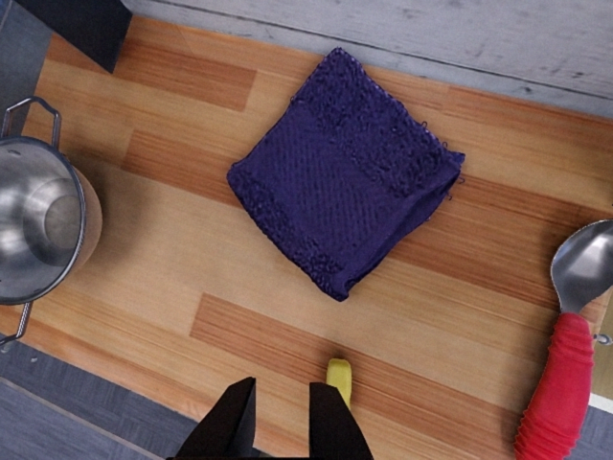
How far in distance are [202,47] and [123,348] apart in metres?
0.21

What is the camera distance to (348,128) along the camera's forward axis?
0.13m

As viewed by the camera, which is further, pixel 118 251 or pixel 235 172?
pixel 118 251

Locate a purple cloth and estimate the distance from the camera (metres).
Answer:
[355,134], 0.132 metres

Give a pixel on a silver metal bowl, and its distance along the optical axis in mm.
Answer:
(65, 208), 164 mm

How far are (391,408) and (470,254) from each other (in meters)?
0.10

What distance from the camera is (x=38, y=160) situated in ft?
0.49

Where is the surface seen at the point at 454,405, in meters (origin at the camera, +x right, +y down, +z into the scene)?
(0.085, 0.101, 0.132)

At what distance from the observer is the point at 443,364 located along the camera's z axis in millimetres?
133

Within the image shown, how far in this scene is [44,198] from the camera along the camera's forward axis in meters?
0.16

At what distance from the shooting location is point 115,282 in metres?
0.16

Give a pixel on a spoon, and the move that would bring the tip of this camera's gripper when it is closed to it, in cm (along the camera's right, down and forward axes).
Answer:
(568, 380), offset (13.8, -0.3, 1.3)

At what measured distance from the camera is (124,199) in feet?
0.53

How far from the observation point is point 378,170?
12.9 cm

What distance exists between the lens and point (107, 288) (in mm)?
160

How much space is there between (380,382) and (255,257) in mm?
107

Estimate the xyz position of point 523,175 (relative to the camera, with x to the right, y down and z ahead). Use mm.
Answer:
(125, -31, 132)

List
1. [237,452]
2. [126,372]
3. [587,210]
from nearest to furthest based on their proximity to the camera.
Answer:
[237,452] → [587,210] → [126,372]

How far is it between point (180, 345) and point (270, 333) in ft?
0.20

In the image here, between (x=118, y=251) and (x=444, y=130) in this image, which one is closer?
(x=444, y=130)
